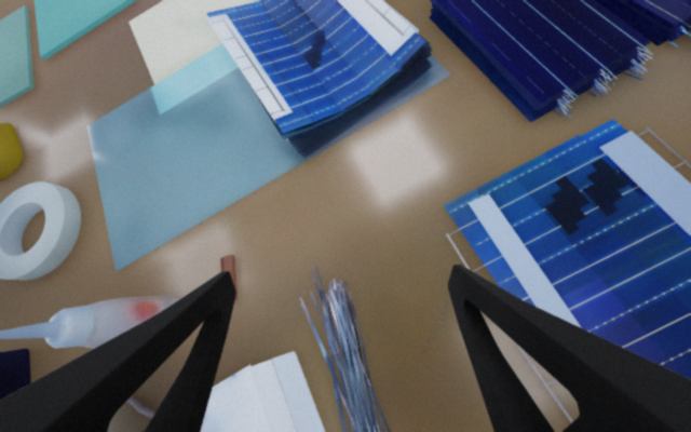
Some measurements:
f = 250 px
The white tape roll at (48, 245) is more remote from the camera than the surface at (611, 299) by ten centimetres.
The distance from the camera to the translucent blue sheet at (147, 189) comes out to thirty-one centimetres.
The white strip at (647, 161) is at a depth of twenty-one centimetres.
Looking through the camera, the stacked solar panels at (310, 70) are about twenty-nine centimetres away.
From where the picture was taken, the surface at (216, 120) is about thirty-two centimetres away.
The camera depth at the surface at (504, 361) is nine centimetres.
